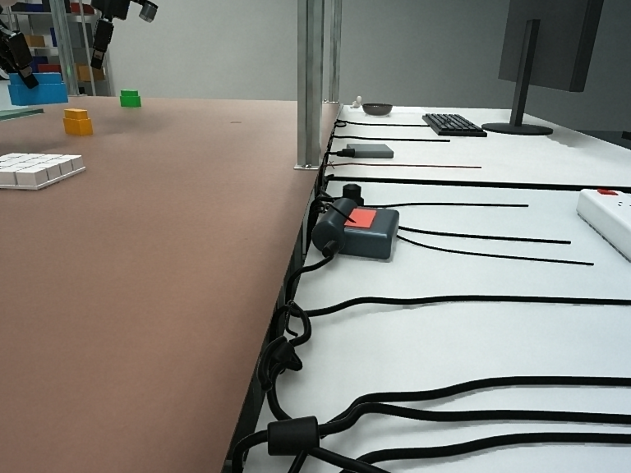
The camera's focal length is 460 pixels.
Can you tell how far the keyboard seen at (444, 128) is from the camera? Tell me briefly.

Roughly 125.5cm.

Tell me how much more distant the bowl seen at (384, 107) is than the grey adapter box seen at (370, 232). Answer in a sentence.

The bowl seen at (384, 107) is farther by 112.7cm.

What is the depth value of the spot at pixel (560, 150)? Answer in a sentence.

The spot at pixel (560, 150) sits about 108.7cm away.

